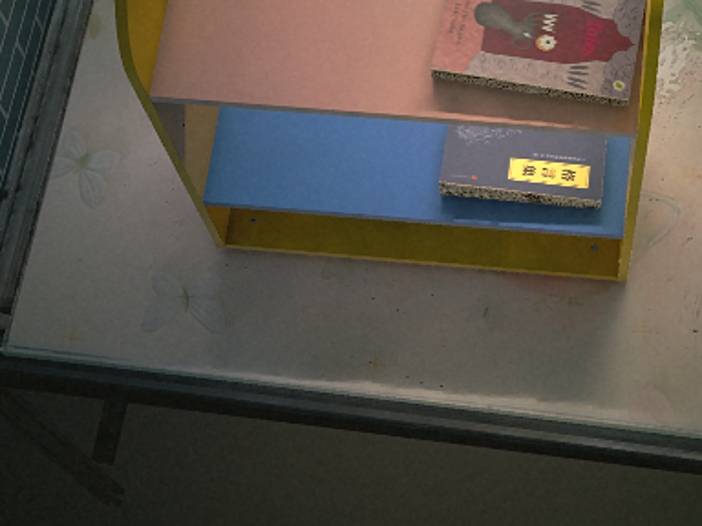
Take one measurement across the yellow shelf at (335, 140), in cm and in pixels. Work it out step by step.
True size ≈ 52.4 cm
Edges: (160, 140), (648, 140)
Size in pixels = 648 − 160 = 488 px
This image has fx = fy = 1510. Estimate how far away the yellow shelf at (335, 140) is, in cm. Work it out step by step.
Depth = focal length × true size ÷ size in pixels = 1510 × 52.4 ÷ 488 = 162.1 cm
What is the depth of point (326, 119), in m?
1.79
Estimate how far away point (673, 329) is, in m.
1.83
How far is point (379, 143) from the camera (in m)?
1.77
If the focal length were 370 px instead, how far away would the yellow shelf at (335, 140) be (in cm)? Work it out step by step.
Depth = focal length × true size ÷ size in pixels = 370 × 52.4 ÷ 488 = 39.7 cm
